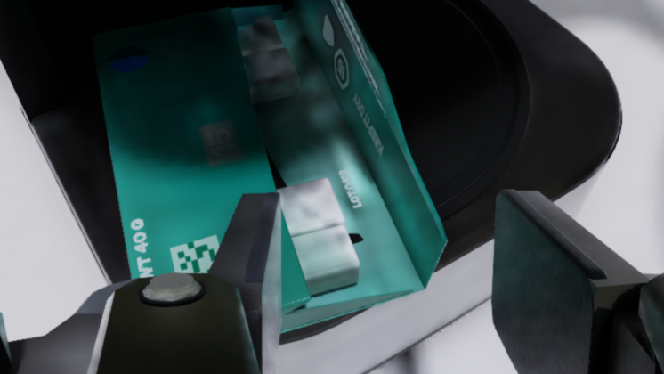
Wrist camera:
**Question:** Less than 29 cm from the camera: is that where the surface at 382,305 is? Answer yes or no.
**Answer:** yes

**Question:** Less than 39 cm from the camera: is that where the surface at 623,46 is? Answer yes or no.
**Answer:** yes

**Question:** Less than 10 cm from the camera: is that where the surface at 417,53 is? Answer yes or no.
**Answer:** no

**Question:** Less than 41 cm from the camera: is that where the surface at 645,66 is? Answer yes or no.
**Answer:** yes

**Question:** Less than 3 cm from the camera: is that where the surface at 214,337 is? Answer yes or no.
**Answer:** no

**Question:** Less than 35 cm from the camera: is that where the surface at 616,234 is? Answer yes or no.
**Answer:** yes

